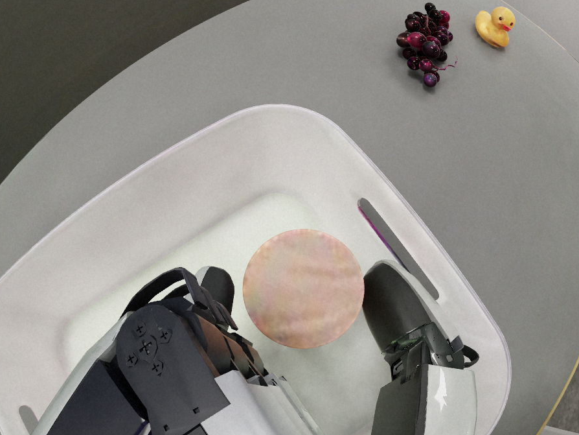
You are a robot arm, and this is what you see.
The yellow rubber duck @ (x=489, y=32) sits 29.8 cm from the camera.
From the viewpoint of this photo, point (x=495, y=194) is 22.8 cm away.
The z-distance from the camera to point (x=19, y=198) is 23.3 cm.
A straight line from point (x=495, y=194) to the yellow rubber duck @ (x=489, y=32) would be 28.8 cm long.
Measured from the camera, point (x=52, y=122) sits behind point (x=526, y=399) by 21.2 cm.
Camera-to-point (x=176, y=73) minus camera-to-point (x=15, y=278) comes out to 16.3 cm.
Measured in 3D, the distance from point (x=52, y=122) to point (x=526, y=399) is 75.4 cm.
